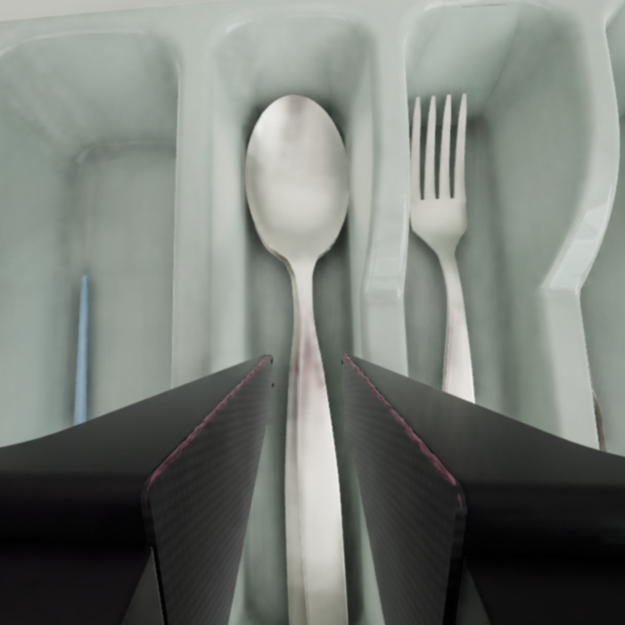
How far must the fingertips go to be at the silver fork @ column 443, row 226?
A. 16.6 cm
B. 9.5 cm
B

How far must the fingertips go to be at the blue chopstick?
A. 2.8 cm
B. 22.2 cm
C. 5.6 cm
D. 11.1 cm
D

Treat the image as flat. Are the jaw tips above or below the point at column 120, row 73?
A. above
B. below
B

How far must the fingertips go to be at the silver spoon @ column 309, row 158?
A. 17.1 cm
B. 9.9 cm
B

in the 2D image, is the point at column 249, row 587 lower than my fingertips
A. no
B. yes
B

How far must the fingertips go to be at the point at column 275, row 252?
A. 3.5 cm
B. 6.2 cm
B

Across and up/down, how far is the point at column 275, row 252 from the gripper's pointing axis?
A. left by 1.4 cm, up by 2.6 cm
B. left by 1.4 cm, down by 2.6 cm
A

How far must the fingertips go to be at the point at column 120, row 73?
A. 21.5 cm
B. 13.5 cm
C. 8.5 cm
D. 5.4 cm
B

